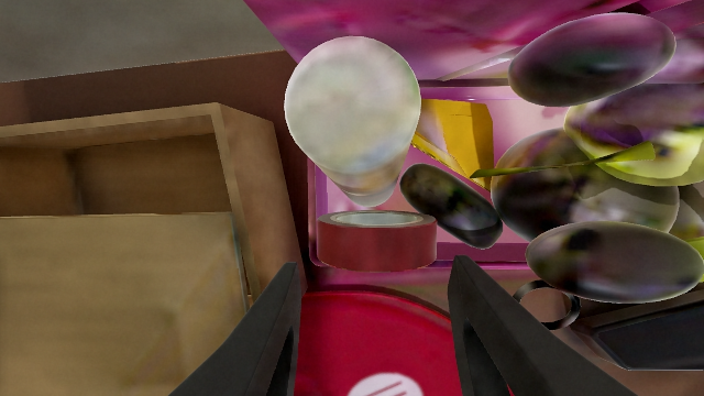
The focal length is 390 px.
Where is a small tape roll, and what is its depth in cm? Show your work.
Location: (342, 242)
Endpoints: (316, 241), (436, 241)
Size in pixels = 436 - 316 = 120 px
Real size ≈ 3.6 cm
Depth = focal length · real size / size in pixels = 390 · 3.6 / 120 = 11.7 cm
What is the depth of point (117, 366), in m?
0.104
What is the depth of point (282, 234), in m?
0.131
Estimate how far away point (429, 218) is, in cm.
12.2
